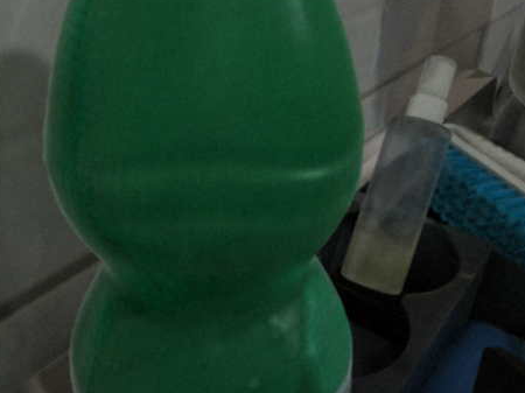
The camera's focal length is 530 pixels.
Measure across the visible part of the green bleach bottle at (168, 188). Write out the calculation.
Physical span ≈ 6.7 cm
Opposite edges: (52, 188), (357, 188)
Apparent span = 357 − 52 = 305 px
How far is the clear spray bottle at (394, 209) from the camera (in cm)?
32.5
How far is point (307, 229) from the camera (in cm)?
11.2
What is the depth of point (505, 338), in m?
0.296
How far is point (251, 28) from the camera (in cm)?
9.6
